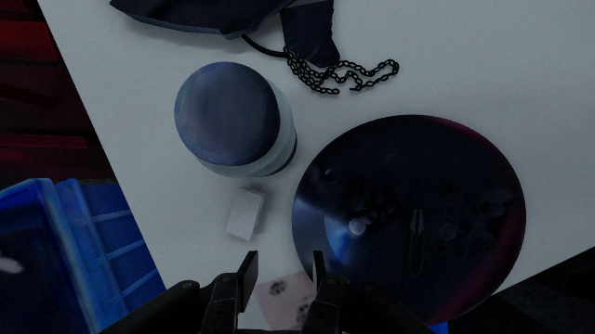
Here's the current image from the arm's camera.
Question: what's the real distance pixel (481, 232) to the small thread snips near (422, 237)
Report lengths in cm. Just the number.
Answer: 6.9

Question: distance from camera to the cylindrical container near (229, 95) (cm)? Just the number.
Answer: 11.5

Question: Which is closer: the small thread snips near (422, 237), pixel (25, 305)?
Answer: small thread snips near (422, 237)

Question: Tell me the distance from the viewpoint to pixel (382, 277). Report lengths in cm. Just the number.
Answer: 22.5

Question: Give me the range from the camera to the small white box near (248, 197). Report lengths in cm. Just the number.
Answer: 21.3

